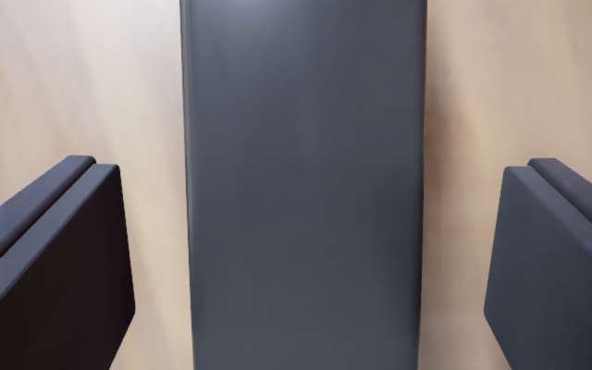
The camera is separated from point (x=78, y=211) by 6.0 centimetres.
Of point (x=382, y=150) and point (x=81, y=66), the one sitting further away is point (x=81, y=66).
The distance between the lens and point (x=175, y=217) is 12.0 centimetres.
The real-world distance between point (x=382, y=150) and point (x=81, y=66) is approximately 7.8 centimetres.
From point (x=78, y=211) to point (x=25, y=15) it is 7.2 centimetres.
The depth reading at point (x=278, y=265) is 6.4 centimetres.
